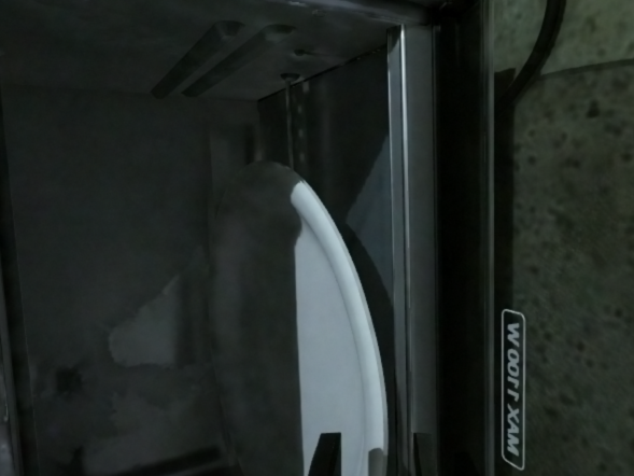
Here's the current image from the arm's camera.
Euclidean distance to the spot at pixel (99, 138) from fingertips (inches): 11
side offset from the fingertips to the spot at pixel (216, 124) (inches): 5 to the left
depth to the spot at pixel (216, 124) (inches): 14
wrist-cam vertical offset from the gripper axis to the spot at pixel (216, 124) (inches): 5 up
